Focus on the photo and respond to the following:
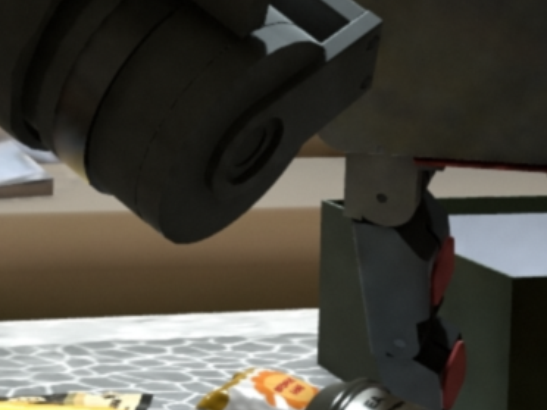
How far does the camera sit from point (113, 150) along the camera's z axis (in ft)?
1.866

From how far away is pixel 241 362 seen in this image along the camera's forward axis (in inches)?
55.69

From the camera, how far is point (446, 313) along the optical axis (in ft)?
3.850

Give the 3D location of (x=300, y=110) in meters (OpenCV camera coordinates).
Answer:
(0.008, -0.028, 0.592)

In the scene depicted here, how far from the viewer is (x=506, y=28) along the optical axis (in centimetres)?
87.9

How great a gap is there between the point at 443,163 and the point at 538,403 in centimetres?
21.5

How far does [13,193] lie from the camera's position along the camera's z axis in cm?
217.4

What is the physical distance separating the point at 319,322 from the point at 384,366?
1.185ft

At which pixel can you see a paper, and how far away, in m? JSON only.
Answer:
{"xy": [3, 163], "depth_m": 2.310}

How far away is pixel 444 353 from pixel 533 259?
41.7 centimetres

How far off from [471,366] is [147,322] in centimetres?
46.5

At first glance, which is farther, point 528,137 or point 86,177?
point 528,137

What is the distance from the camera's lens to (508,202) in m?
1.434

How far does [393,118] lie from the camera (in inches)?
36.76

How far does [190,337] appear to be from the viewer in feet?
4.917

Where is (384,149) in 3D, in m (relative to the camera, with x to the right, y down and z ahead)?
(0.053, -0.027, 0.947)

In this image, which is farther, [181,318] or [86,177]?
[181,318]
